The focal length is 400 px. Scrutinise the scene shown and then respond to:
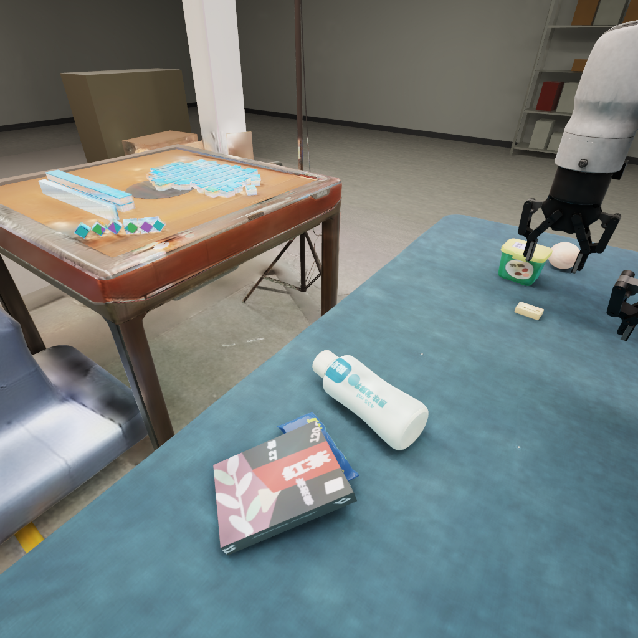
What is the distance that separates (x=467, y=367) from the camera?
24.72 inches

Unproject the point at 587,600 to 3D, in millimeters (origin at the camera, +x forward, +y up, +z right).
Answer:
(366, -260, 247)

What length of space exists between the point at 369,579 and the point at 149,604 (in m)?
0.203

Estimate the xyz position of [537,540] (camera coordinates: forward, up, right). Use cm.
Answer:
(41.0, -22.9, 22.6)

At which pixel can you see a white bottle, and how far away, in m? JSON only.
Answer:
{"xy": [341, 375], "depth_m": 0.525}

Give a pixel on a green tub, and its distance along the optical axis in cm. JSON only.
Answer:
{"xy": [516, 274], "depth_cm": 84.0}

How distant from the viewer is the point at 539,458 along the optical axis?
491mm

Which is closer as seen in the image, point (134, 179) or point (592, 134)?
point (592, 134)

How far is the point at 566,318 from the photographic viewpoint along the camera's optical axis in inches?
29.26

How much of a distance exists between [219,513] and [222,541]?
0.029 metres

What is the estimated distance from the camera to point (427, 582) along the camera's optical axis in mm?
377

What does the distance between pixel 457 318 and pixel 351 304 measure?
7.89 inches

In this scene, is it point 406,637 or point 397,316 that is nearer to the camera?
point 406,637

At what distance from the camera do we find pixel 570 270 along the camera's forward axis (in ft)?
2.966

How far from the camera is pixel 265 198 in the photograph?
4.336ft

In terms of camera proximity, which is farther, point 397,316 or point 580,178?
point 397,316

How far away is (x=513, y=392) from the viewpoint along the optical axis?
1.917 feet

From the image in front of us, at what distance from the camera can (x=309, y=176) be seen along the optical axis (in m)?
1.505

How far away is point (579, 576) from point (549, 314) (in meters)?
0.489
